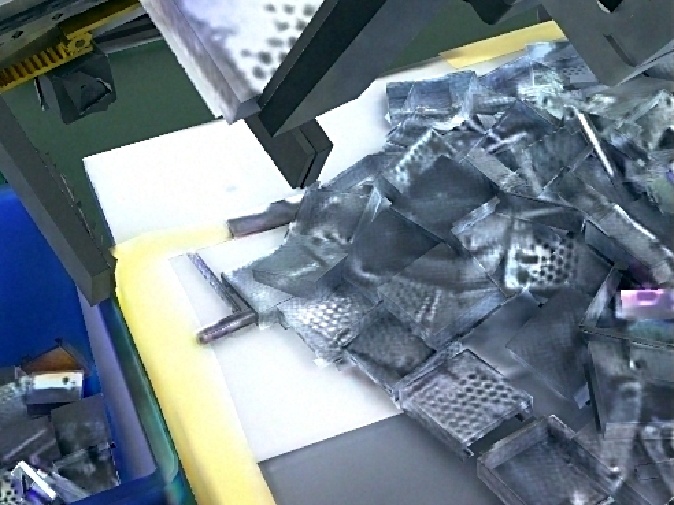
the shallow grey metal box at (x=444, y=407) measured width	4.4 centimeters
range to the shallow grey metal box at (x=444, y=407)	45.8 centimeters
